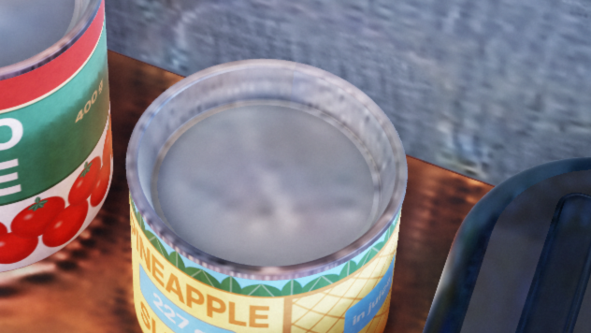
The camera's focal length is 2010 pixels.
The depth of the spot at pixel 583,88 is 50.8 cm.
The estimated distance from the yellow pineapple can at 253,142 to the spot at pixel 457,7 is 6.2 cm.
The yellow pineapple can at 253,142 is at a depth of 49.4 cm.
From the lens, the spot at pixel 138,167 is about 47.6 cm away.
In camera coordinates, the spot at pixel 97,281 has a depth of 52.5 cm.
